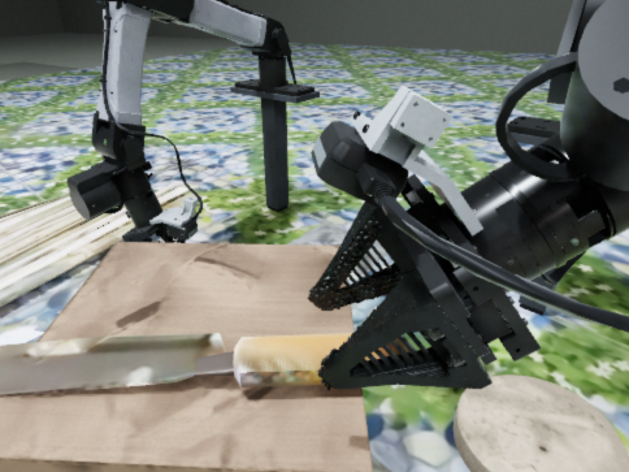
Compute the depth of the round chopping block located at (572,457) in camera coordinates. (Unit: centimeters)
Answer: 51.0 cm
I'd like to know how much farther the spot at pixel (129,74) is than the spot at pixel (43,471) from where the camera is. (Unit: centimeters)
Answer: 41.8 cm
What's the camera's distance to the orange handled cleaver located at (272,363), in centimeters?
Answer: 27.0 cm
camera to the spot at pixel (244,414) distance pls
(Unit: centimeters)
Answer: 26.8 cm
